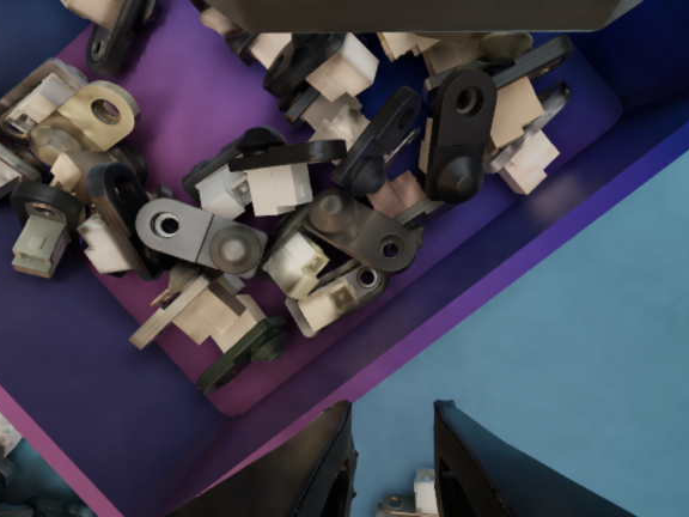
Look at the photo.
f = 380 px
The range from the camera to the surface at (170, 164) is 0.186 meters.
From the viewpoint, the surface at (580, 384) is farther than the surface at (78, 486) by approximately 0.030 meters.
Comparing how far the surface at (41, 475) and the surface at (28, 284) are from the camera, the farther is the surface at (41, 475).
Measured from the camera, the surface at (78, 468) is 0.138 meters away.
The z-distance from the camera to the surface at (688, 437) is 0.162 meters.
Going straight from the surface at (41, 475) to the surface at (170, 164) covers 0.177 meters.
